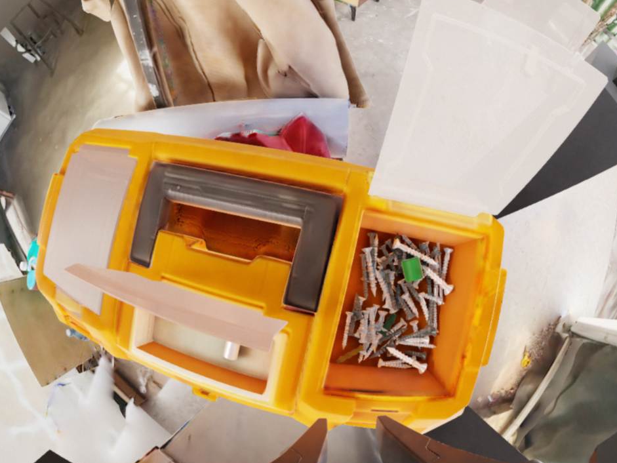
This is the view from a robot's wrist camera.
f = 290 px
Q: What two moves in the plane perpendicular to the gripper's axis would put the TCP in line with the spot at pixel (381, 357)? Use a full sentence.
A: The gripper should go 38 mm to the right and 25 mm down.
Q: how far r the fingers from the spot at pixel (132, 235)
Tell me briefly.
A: That's about 203 mm.
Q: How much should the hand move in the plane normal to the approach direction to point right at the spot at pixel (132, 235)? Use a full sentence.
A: Move the gripper 164 mm to the left and 79 mm up.
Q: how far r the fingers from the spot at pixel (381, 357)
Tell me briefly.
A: That's about 123 mm.
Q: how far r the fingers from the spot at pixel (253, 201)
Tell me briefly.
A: That's about 147 mm.
